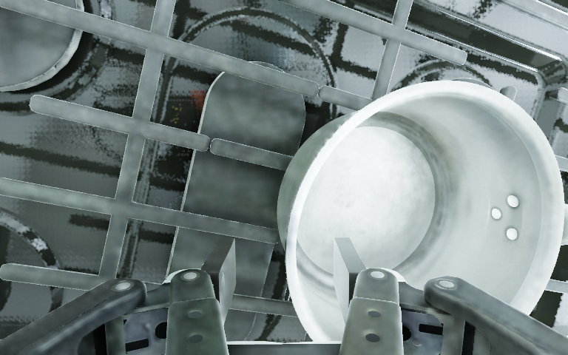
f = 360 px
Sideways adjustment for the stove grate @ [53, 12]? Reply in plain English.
12.5 cm to the left.
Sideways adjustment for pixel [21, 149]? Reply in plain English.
18.8 cm to the left.
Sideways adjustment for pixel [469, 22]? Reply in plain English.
15.7 cm to the right.
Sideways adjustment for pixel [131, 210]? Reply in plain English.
9.4 cm to the left.
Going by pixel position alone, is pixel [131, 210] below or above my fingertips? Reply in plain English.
In the shot, pixel [131, 210] is above the fingertips.
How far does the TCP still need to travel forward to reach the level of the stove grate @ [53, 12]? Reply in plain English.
Close to 5.8 cm.
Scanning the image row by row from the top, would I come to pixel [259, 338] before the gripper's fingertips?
No.
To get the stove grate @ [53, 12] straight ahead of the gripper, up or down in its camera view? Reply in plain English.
Up, as the camera sees it.
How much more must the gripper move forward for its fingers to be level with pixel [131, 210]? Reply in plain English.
Something like 6.5 cm.
